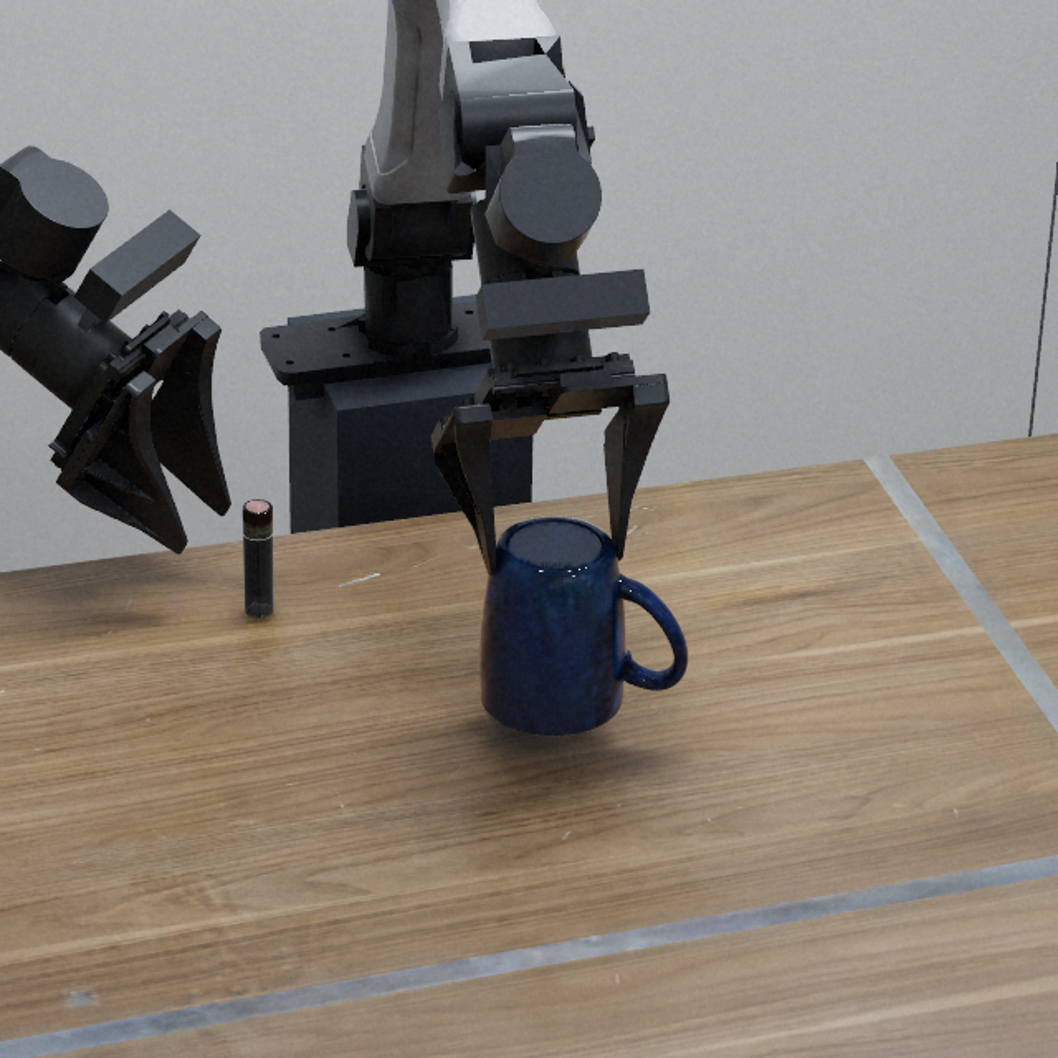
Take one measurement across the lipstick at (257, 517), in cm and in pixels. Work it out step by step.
Physical size ≈ 2.5 cm
Edges: (257, 499), (257, 540)
Size in pixels = 540 - 499 = 41 px
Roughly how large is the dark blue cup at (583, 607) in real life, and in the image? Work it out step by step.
Physical size ≈ 12.2 cm
Edges: (583, 521), (583, 732)
Size in pixels = 732 - 521 = 211 px
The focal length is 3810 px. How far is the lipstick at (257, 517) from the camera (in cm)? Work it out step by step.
Distance from the camera = focal length * physical size / size in pixels = 3810 * 2.5 / 41 = 232.3 cm
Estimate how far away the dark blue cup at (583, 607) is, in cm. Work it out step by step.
Distance from the camera = focal length * physical size / size in pixels = 3810 * 12.2 / 211 = 220.3 cm
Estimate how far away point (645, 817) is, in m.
2.177
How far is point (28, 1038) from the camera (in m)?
1.993
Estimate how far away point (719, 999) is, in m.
2.034
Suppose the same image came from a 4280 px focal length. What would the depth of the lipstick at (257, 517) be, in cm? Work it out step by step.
Distance from the camera = focal length * physical size / size in pixels = 4280 * 2.5 / 41 = 261.0 cm
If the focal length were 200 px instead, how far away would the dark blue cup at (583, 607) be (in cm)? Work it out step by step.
Distance from the camera = focal length * physical size / size in pixels = 200 * 12.2 / 211 = 11.6 cm
